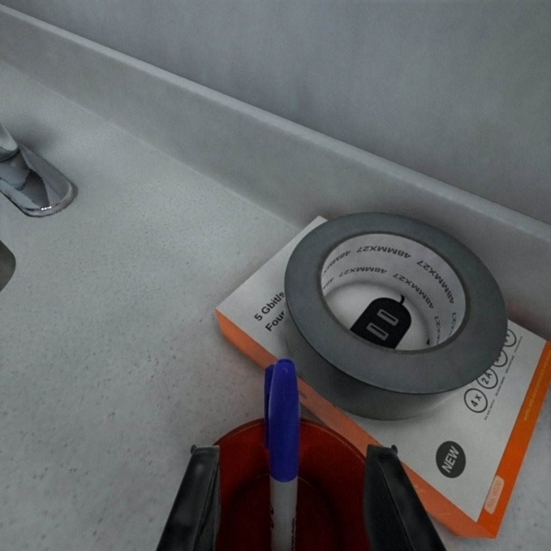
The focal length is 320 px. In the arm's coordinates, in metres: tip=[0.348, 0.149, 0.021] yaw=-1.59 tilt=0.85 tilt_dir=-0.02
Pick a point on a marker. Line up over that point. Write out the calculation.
Marker: at (284, 522)
Where the gripper would land: (288, 491)
Error right in the picture ≈ -0.002 m
Error up in the picture ≈ -0.010 m
Picture right, in the arm's axes = (cos(yaw), sin(yaw)) = (cos(-1.59), sin(-1.59)) = (-0.019, -1.000)
Picture up, in the arm's axes = (-sin(yaw), cos(yaw)) = (1.000, -0.019)
Move = error right × picture right + error up × picture up = -0.002 × (-0.019, -1.000) + (-0.010) × (1.000, -0.019) = (-0.010, 0.002) m
Target = tip + move = (0.348, 0.149) + (-0.010, 0.002) = (0.338, 0.151) m
Length of the move = √((-0.010)² + 0.002²) = 0.010 m
Lined up before the move (within 0.02 m)? 0.010 < 0.02, so yes
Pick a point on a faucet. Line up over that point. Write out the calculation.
Faucet: at (39, 200)
Where the gripper would land: (288, 491)
Error right in the picture ≈ -0.258 m
Error up in the picture ≈ 0.263 m
Picture right, in the arm's axes = (cos(yaw), sin(yaw)) = (cos(-1.59), sin(-1.59)) = (-0.019, -1.000)
Picture up, in the arm's axes = (-sin(yaw), cos(yaw)) = (1.000, -0.019)
Move = error right × picture right + error up × picture up = -0.258 × (-0.019, -1.000) + 0.263 × (1.000, -0.019) = (0.268, 0.253) m
Target = tip + move = (0.348, 0.149) + (0.268, 0.253) = (0.616, 0.402) m
Length of the move = √(0.268² + 0.253²) = 0.369 m
Lined up before the move (within 0.02 m)? 0.369 ≥ 0.02, so no
